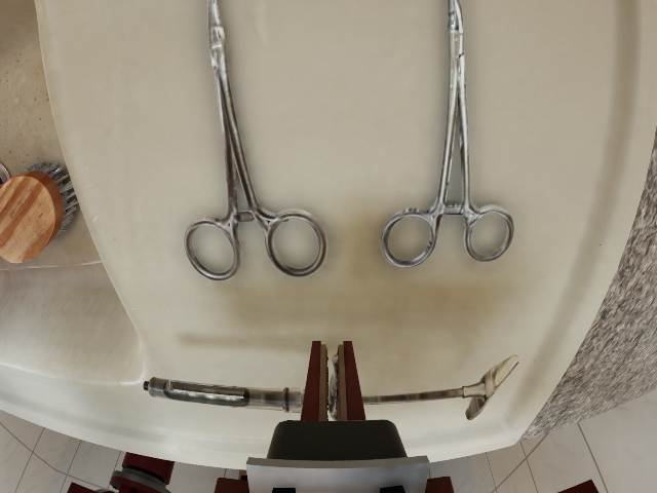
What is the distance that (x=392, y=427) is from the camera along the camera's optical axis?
5.5 cm

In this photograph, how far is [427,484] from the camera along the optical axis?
0.066 m

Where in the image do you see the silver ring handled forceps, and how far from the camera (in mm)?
(455, 41), 96 mm

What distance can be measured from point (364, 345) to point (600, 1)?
0.211m

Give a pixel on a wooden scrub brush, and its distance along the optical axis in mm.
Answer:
[23, 196], 191 mm

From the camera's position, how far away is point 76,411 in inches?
9.75

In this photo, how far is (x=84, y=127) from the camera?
0.371 ft

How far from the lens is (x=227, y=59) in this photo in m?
0.104

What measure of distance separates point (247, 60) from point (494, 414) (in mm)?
293

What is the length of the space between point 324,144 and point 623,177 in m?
0.140

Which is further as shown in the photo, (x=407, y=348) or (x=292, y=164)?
(x=407, y=348)

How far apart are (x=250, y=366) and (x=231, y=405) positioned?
5.1cm

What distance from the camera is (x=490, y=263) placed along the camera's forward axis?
0.493 feet

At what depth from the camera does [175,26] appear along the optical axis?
96mm

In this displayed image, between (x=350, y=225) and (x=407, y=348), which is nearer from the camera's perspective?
(x=350, y=225)

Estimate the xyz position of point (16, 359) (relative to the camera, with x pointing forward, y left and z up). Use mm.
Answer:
(221, 318, -116)

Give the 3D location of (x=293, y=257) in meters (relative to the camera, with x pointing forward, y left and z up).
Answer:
(0.148, 0.016, -0.005)

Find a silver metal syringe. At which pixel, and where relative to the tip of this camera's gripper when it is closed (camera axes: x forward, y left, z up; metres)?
(258, 397), offset (0.002, 0.033, -0.019)

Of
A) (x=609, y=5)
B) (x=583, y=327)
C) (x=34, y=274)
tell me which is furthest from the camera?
(x=34, y=274)

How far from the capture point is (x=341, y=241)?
14.4 centimetres
